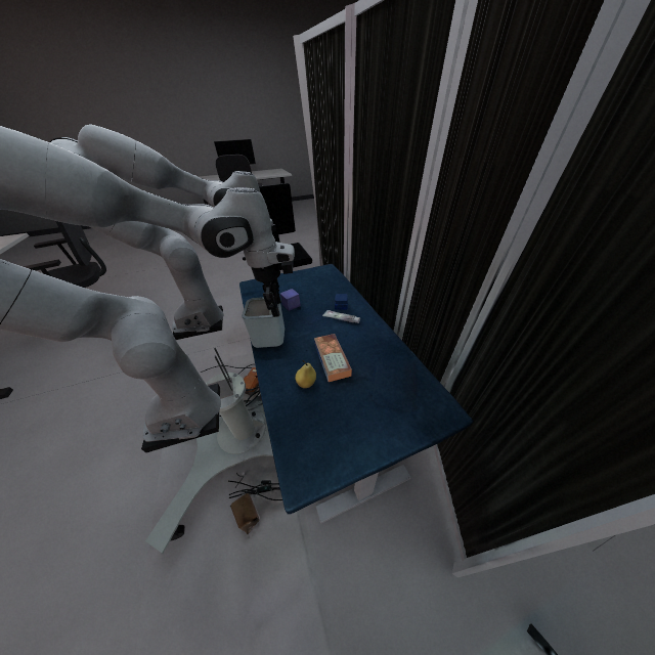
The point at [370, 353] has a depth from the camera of 96.2 centimeters.
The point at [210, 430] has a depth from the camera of 72.6 centimeters.
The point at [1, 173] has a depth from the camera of 31.3 centimeters.
